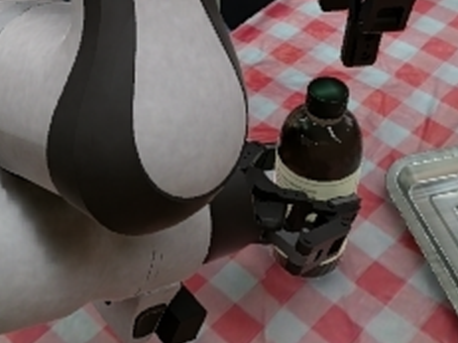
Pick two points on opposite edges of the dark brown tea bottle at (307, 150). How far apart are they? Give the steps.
Actual size ≈ 6.1 cm
Endpoints: (277, 147), (362, 158)
Apparent size = √((362 - 277)² + (158 - 147)²) = 86 px
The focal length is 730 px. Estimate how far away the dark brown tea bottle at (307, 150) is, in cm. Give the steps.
Distance = focal length × actual size / apparent size = 730 × 6.1 / 86 = 51.8 cm
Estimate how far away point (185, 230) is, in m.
0.428
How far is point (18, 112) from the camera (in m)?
0.326
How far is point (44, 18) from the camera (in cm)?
35.1
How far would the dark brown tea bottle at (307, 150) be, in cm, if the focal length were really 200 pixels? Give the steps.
Distance = focal length × actual size / apparent size = 200 × 6.1 / 86 = 14.2 cm
